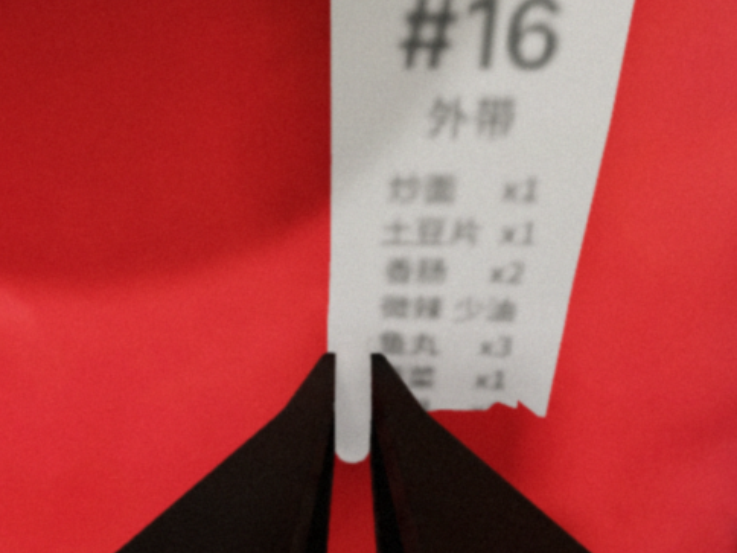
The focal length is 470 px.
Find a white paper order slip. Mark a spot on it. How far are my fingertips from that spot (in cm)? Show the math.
Where the fingertips would meet: pixel (353, 372), depth ≈ 11.9 cm
White paper order slip: pixel (443, 89), depth ≈ 9.3 cm
Forward = object depth − fingertip depth = 9.3 − 11.9 = -2.6 cm
Right of the fingertips ≈ 1.8 cm
Down from the fingertips ≈ -6.0 cm
Straight-line distance = √(forward² + right² + down²) = √((-2.6)² + 1.8² + (-6.0)²) = 6.8 cm
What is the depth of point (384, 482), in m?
0.099
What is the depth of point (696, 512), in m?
0.129
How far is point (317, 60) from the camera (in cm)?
9.3
